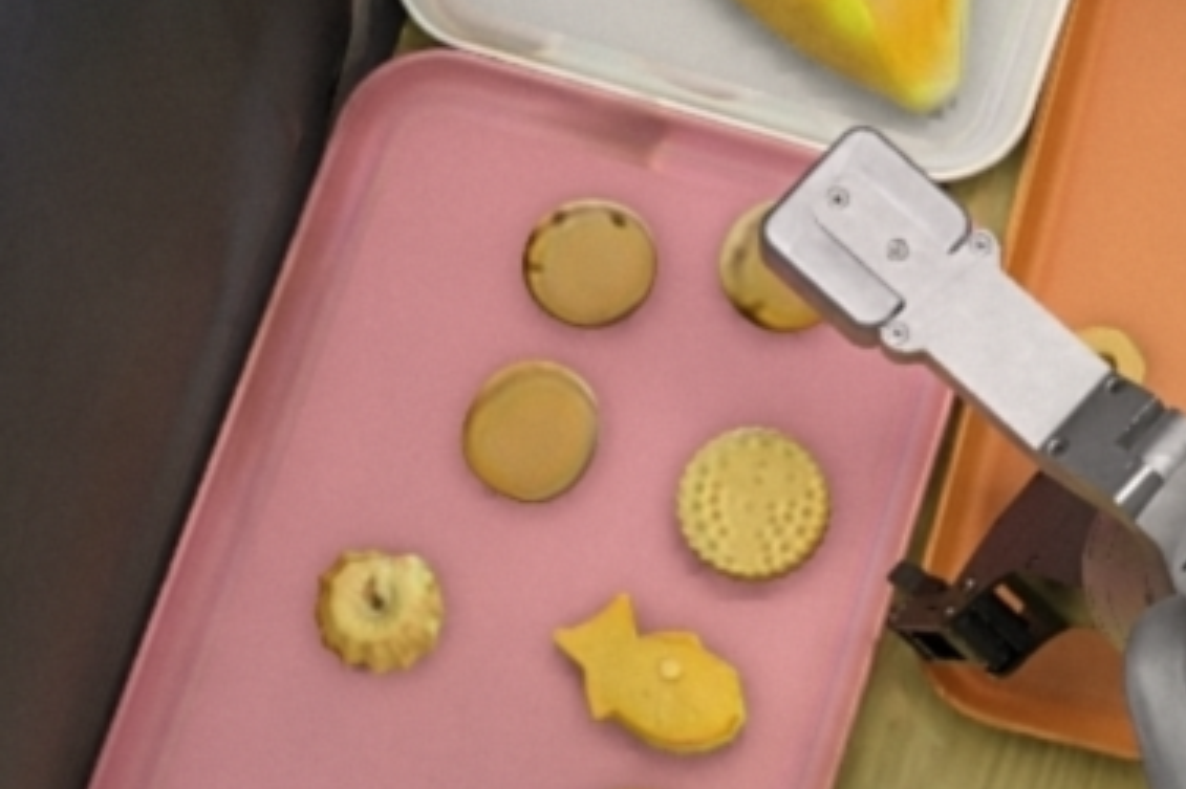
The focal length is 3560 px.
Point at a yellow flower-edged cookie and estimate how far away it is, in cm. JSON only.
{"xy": [388, 601], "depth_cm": 110.5}
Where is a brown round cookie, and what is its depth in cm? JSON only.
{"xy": [508, 425], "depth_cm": 112.2}
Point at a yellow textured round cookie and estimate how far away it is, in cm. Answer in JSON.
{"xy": [759, 498], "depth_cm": 111.0}
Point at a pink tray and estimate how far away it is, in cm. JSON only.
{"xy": [237, 718], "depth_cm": 110.4}
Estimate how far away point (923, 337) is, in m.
0.891
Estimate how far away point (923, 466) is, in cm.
111.2
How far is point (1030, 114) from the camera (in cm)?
114.4
